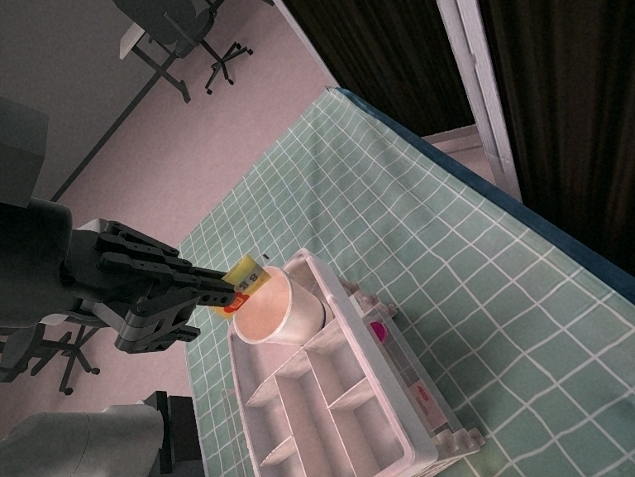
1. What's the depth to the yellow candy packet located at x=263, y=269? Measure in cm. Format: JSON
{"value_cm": 28.9}
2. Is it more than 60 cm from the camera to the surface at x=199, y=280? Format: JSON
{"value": false}
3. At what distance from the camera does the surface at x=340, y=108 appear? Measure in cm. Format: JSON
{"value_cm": 82.6}
